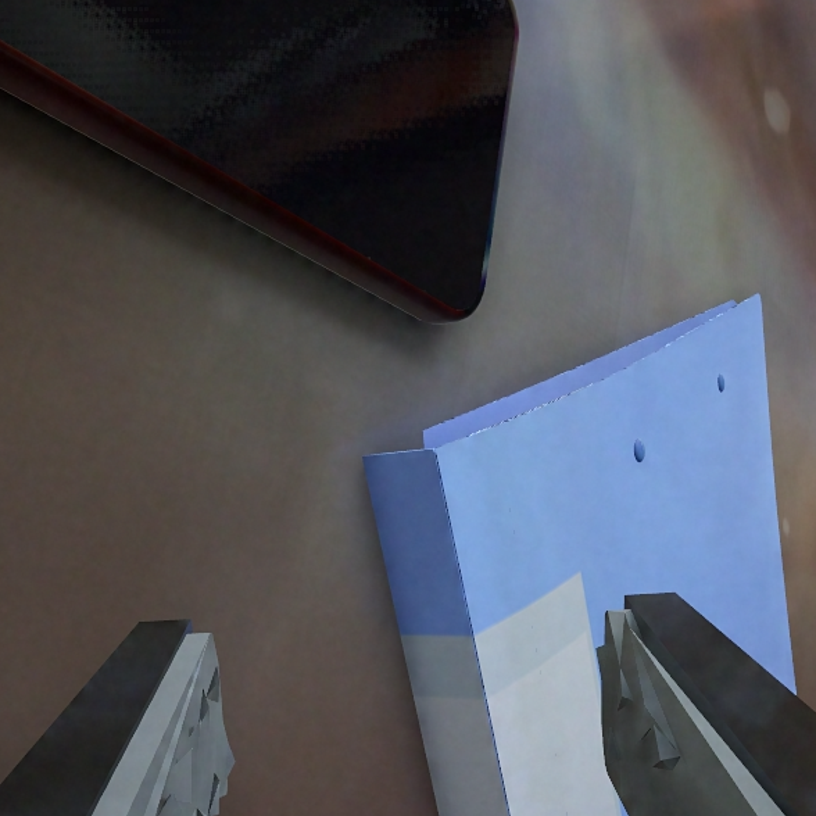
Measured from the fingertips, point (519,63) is 206 mm away.
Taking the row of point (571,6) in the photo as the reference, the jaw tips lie below it.
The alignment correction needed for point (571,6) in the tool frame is 58 mm right and 117 mm up.
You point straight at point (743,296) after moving 157 mm right and 28 mm up.
